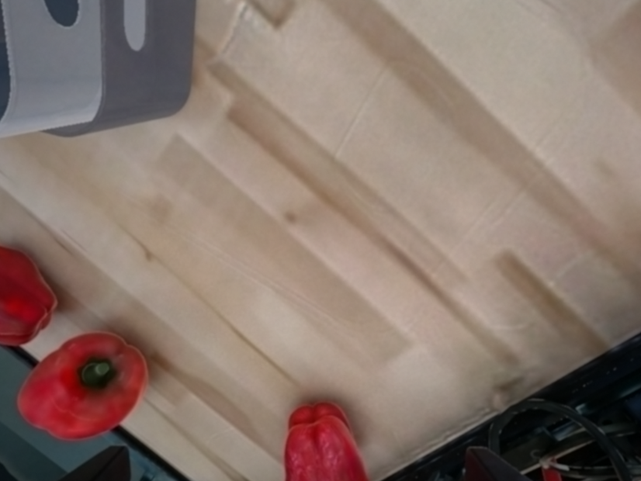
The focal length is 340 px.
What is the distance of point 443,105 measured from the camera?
7.64 inches

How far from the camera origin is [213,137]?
0.726 ft

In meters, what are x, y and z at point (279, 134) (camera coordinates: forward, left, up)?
(0.214, 0.026, 0.065)

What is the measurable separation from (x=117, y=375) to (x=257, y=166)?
0.192 m

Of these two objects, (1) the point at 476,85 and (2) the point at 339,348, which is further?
(2) the point at 339,348

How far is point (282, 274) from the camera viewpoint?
0.244m

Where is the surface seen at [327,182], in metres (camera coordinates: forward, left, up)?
(0.218, -0.004, 0.036)

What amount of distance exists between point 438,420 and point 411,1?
0.274 m

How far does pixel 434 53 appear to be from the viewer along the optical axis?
187 mm

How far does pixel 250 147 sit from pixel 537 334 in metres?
0.221

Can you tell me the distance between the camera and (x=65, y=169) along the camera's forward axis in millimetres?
247

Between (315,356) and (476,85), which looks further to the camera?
(315,356)

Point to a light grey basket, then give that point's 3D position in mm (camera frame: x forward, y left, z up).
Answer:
(45, 100), at (117, 95, 48)

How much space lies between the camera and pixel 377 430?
10.78 inches

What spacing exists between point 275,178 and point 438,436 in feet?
0.759

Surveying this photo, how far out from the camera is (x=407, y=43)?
18.8cm

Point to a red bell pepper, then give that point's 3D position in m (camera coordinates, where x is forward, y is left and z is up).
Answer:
(327, 470), at (0.225, -0.004, -0.154)

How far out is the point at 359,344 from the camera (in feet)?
0.824

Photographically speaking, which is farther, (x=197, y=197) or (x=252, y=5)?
(x=197, y=197)
